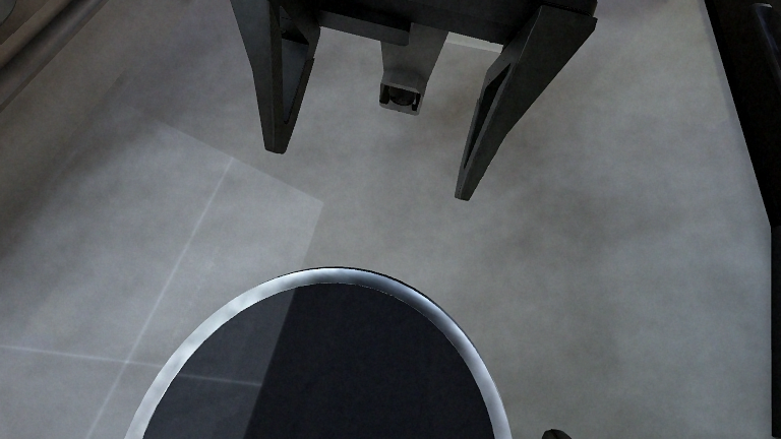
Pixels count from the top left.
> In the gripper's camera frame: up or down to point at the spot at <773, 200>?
Up.
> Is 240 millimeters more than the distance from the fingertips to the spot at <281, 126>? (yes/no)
Yes.
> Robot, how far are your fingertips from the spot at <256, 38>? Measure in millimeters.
About 149 millimeters.
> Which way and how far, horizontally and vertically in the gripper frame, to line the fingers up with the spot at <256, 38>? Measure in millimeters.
Left: 53 millimeters, then up: 122 millimeters.
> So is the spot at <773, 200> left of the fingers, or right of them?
Right.
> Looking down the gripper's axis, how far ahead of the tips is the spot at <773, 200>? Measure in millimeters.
About 194 millimeters.
